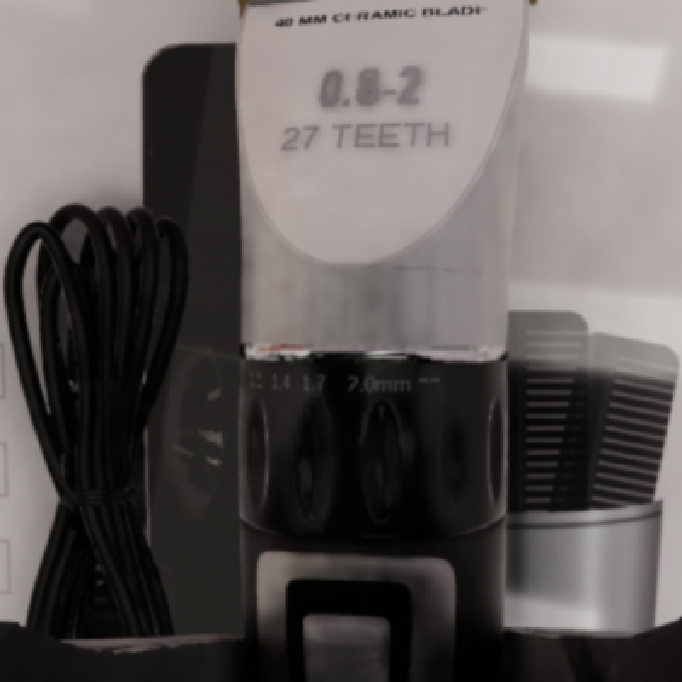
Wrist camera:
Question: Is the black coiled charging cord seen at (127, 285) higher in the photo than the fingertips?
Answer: Yes.

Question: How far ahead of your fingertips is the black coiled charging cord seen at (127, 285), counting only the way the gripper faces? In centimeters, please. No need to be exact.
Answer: 4 centimeters.

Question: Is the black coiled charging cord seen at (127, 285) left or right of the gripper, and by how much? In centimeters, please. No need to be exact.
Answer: I'd say 4 centimeters to the left.

